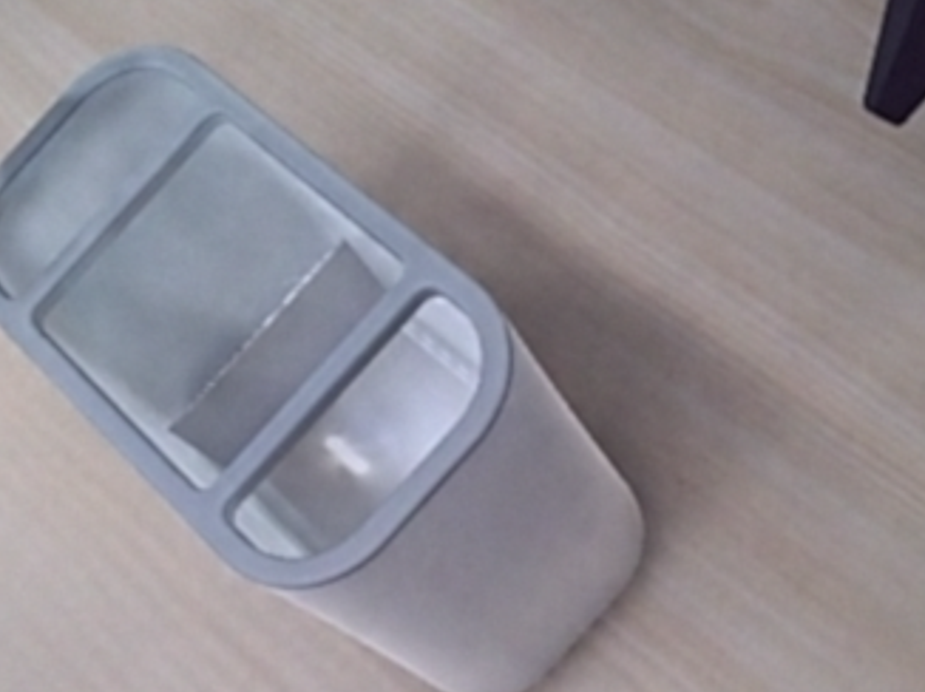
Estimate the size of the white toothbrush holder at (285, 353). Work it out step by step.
Actual span ≈ 18.0 cm
Opposite edges: (31, 130), (582, 631)
Apparent span = sqrt((582 - 31)^2 + (631 - 130)^2) = 745 px
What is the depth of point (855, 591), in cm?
43.8
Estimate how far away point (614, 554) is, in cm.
44.5
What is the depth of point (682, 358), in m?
0.48
